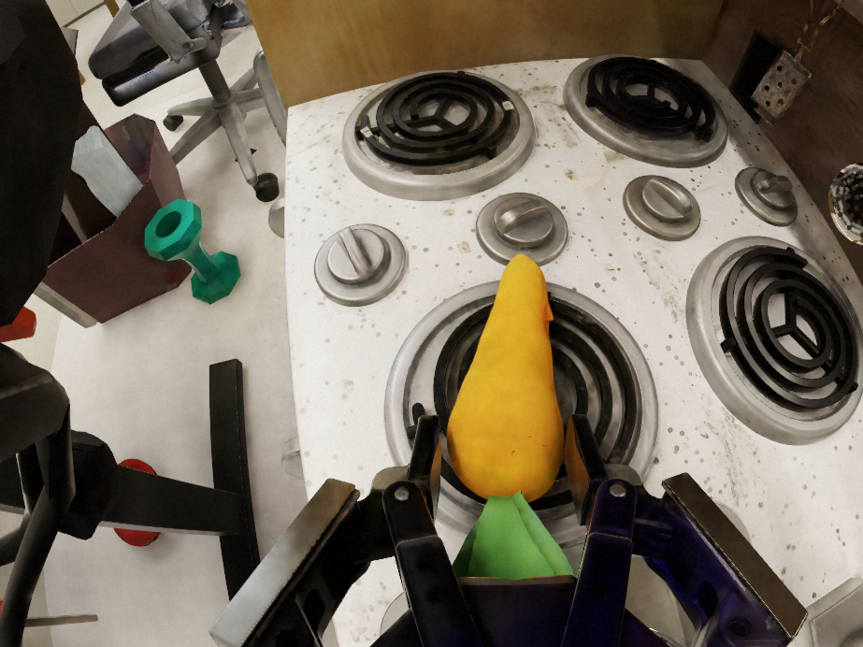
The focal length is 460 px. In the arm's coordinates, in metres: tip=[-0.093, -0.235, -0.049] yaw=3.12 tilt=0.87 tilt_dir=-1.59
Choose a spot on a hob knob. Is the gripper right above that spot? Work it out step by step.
Hob knob: at (679, 201)
Spot straight below the gripper: (500, 440)
Offset right in the picture ≈ 0.111 m
Offset up in the picture ≈ 0.138 m
Picture right, in the arm's axes = (cos(yaw), sin(yaw)) = (cos(3.12), sin(3.12)) = (-1.000, 0.022)
Picture up, in the arm's axes = (-sin(yaw), cos(yaw)) = (-0.022, -1.000)
Move = offset right × picture right + offset up × picture up = 0.111 × (-1.000, 0.022) + 0.138 × (-0.022, -1.000) = (-0.114, -0.136) m
Goal = tip + move = (-0.093, -0.235) + (-0.114, -0.136) = (-0.207, -0.371) m
Distance to move = √((-0.114)² + (-0.136)²) = 0.177 m
Lined up (within 0.02 m)? 0.177 ≥ 0.02, so no
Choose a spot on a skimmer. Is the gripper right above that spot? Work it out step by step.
Skimmer: at (847, 179)
Spot straight below the gripper: (500, 440)
Offset right in the picture ≈ 0.199 m
Offset up in the picture ≈ 0.122 m
Picture right, in the arm's axes = (cos(yaw), sin(yaw)) = (cos(3.12), sin(3.12)) = (-1.000, 0.022)
Picture up, in the arm's axes = (-sin(yaw), cos(yaw)) = (-0.022, -1.000)
Move = offset right × picture right + offset up × picture up = 0.199 × (-1.000, 0.022) + 0.122 × (-0.022, -1.000) = (-0.202, -0.118) m
Goal = tip + move = (-0.093, -0.235) + (-0.202, -0.118) = (-0.295, -0.353) m
Distance to move = √((-0.202)² + (-0.118)²) = 0.234 m
Lined up (within 0.02 m)? 0.234 ≥ 0.02, so no
